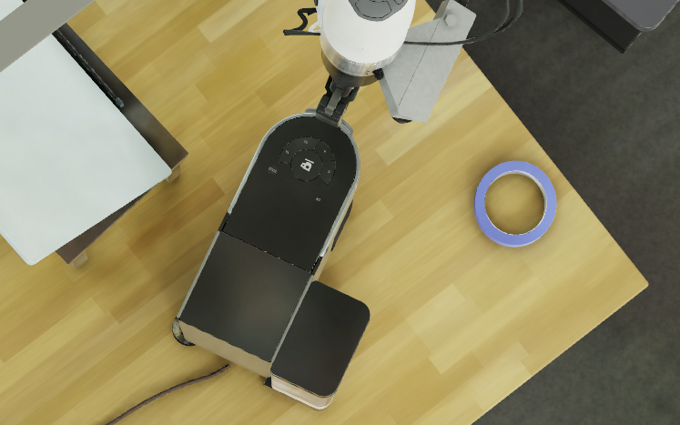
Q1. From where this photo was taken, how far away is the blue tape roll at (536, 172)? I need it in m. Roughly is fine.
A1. Approximately 3.6 metres.

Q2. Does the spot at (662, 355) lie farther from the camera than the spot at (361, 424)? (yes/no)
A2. Yes.

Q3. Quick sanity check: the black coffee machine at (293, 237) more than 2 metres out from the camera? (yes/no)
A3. Yes.

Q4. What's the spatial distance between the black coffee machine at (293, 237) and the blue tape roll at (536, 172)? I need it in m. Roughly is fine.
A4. Approximately 0.4 metres.

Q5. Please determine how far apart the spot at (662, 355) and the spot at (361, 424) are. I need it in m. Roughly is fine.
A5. Approximately 0.9 metres.

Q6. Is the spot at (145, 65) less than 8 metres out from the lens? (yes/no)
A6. Yes.

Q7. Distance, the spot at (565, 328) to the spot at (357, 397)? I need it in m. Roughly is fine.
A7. Approximately 0.3 metres.

